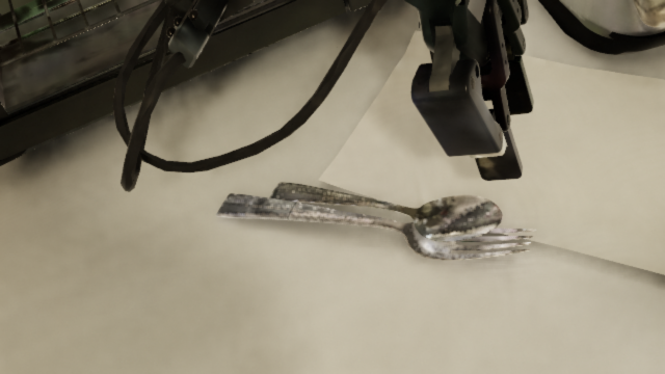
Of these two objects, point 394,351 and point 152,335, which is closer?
point 394,351

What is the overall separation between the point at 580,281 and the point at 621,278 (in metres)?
0.022

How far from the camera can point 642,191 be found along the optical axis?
533 millimetres

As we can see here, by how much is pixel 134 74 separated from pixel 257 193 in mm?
133

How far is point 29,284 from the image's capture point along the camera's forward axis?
0.598m

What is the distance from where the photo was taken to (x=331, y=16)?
26.79 inches

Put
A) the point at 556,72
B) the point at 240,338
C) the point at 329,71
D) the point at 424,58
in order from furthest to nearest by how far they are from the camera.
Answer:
the point at 424,58
the point at 556,72
the point at 240,338
the point at 329,71

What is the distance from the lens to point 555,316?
19.40 inches

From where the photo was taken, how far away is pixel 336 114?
0.641 m

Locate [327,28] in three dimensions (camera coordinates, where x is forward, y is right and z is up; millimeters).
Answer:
(710, -4, 124)

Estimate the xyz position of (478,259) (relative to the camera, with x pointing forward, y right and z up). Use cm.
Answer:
(53.0, 8.5, -4.2)

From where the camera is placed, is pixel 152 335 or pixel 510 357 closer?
pixel 510 357

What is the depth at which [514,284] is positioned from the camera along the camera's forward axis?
0.513 m

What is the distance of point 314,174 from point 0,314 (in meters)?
0.223

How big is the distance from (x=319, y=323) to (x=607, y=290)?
0.162m

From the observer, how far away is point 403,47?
67.3 centimetres

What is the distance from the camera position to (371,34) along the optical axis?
2.270ft
